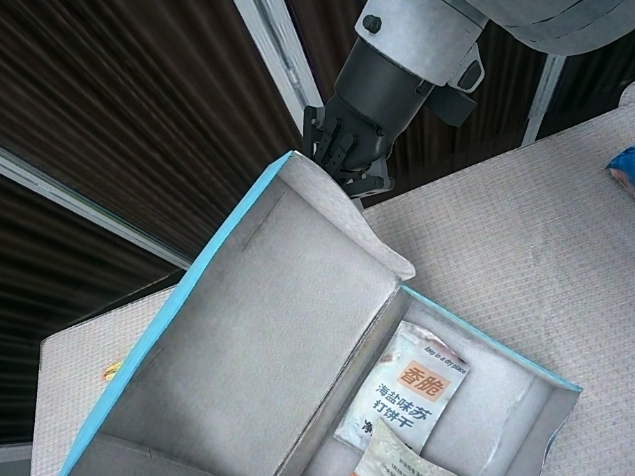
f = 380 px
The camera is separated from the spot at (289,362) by 38.5 cm.
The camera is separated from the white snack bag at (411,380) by 44.7 cm.
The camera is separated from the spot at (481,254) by 52.2 cm.
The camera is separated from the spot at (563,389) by 38.6 cm.
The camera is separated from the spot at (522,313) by 47.8 cm.
